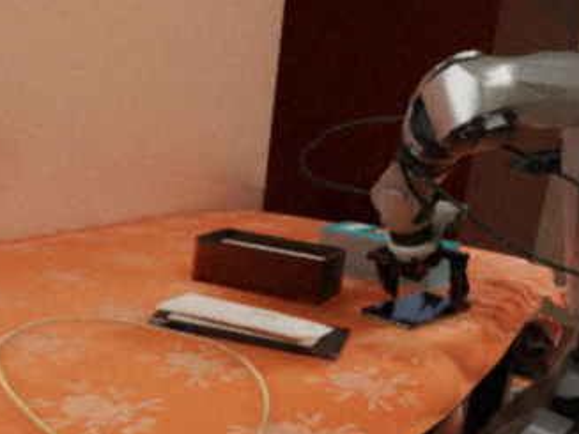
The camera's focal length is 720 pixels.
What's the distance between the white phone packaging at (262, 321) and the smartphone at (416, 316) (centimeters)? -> Roughly 22.5 cm in a straight line.
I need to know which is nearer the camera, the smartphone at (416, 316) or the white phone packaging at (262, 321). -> It looks like the white phone packaging is nearer.
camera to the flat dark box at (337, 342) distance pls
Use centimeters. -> Its depth is about 75.1 cm.
